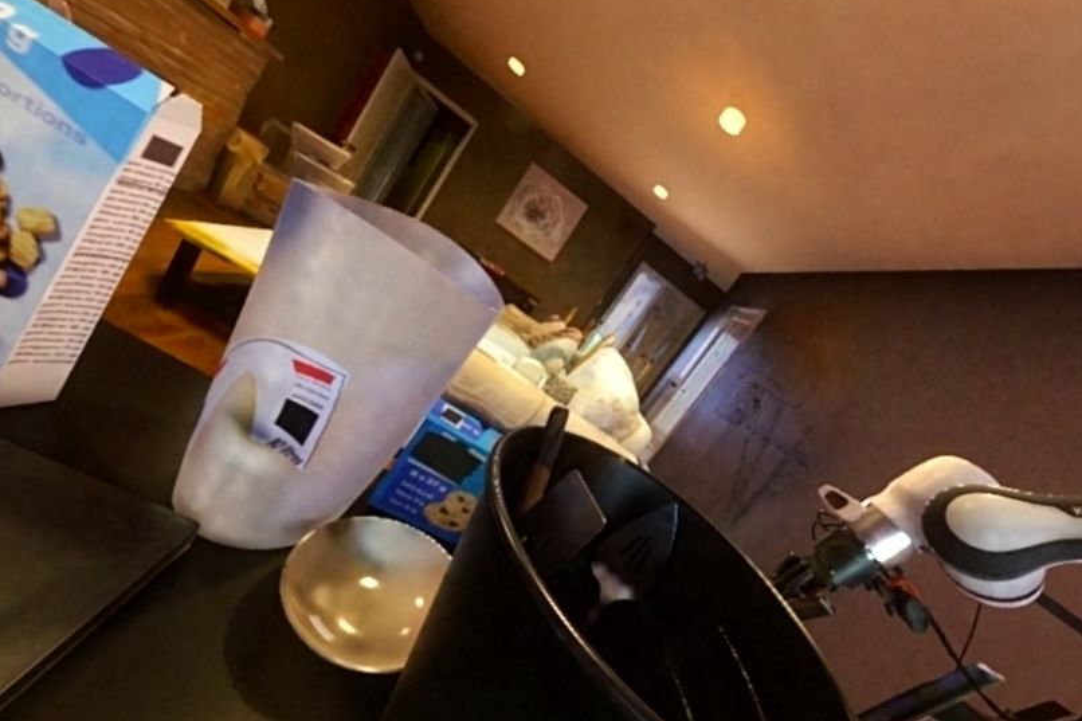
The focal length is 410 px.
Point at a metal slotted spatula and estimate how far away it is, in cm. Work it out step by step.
Location: (626, 578)
Edges: (605, 538), (646, 593)
Apparent size = sqrt((646 - 605)^2 + (593 - 538)^2) = 69 px
Actual size: about 6.5 cm
Depth = focal length * actual size / apparent size = 410 * 6.5 / 69 = 38.6 cm
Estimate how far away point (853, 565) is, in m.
0.554
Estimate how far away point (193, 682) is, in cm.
28.4
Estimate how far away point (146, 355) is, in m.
0.502
